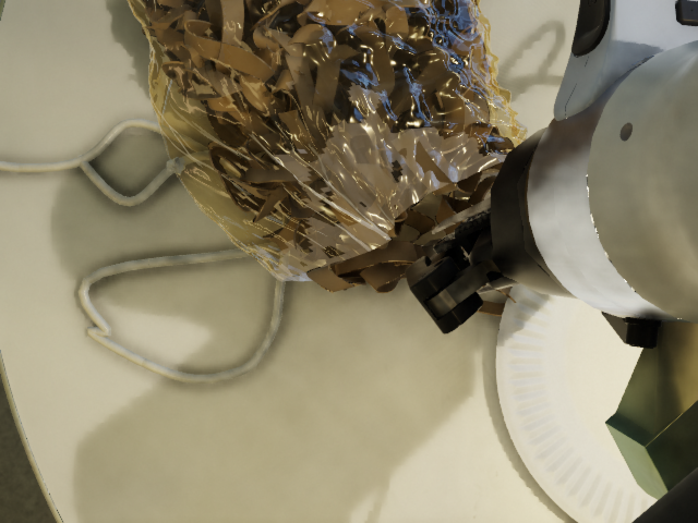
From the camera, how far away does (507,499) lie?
0.510m

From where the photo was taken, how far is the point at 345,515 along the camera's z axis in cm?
50.0

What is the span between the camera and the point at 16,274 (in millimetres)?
503

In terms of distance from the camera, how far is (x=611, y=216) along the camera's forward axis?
0.825 ft

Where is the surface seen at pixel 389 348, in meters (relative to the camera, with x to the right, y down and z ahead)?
(0.024, 0.052, 0.517)

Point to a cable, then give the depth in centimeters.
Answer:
(100, 337), 49.7 centimeters

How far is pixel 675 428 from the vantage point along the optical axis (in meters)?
0.310

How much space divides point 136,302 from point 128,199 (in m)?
0.060

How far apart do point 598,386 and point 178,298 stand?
257 mm

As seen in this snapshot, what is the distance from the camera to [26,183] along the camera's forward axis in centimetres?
51.2

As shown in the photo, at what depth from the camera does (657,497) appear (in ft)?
1.080

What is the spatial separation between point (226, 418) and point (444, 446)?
12.9 centimetres

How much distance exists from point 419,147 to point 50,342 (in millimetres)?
239

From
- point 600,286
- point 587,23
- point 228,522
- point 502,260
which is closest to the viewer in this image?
point 600,286

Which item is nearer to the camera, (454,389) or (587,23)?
(587,23)

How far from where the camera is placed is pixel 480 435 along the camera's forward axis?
1.689 ft

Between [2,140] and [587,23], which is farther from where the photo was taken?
[2,140]

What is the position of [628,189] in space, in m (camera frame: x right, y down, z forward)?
(0.078, -0.020, 0.243)
